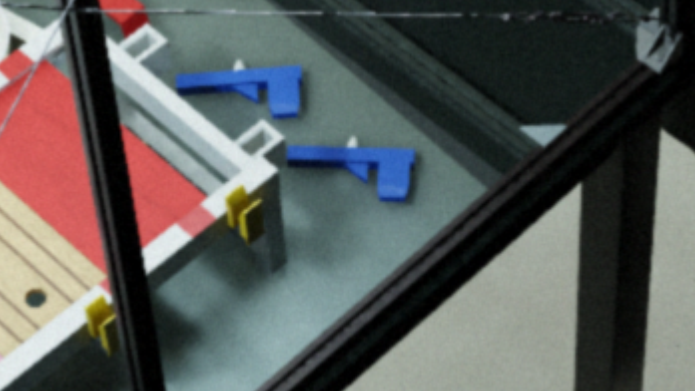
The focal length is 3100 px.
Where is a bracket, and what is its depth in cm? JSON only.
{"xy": [392, 178], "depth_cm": 256.9}
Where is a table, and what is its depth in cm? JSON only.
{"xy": [242, 206], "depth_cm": 241.2}
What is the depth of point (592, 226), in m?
2.821
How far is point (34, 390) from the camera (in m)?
2.481
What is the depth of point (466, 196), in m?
2.571
